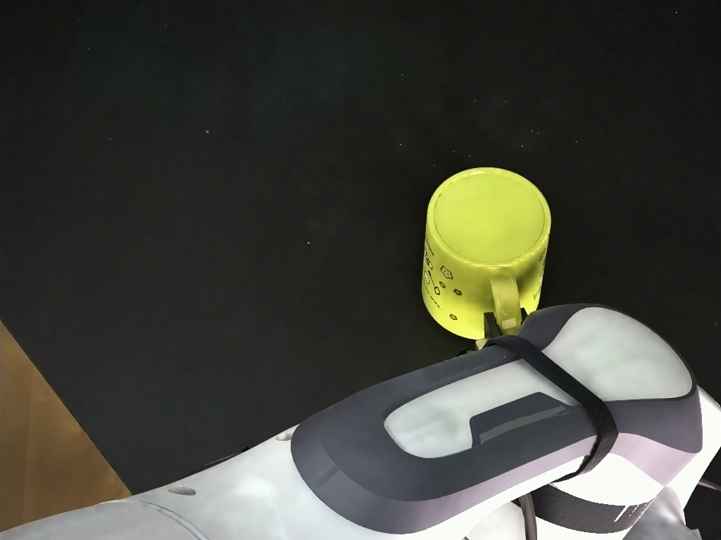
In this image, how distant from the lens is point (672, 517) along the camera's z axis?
2.452ft

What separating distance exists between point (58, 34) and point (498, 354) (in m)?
0.649

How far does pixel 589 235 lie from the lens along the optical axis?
1.094 meters

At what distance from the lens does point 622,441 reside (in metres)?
0.626

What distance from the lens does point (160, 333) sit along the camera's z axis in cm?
106.2

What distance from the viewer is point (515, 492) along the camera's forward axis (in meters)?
0.574

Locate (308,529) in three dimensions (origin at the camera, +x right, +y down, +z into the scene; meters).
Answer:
(-0.018, 0.090, 0.506)

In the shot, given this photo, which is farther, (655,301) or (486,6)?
(486,6)

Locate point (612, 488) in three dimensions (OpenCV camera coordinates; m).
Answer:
(0.112, 0.097, 0.648)

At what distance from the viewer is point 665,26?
1.158 m

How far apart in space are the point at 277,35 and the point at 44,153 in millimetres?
204

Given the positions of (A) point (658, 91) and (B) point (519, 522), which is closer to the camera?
(B) point (519, 522)

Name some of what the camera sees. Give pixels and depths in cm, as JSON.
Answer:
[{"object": "lime green mug", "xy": [509, 226], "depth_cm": 98.4}]

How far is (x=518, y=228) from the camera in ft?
3.224

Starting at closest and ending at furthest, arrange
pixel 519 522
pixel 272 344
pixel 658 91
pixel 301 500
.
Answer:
pixel 301 500 → pixel 519 522 → pixel 272 344 → pixel 658 91

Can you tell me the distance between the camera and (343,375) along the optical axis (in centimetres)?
105.3

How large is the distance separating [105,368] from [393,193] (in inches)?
9.86

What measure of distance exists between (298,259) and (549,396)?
0.500 m
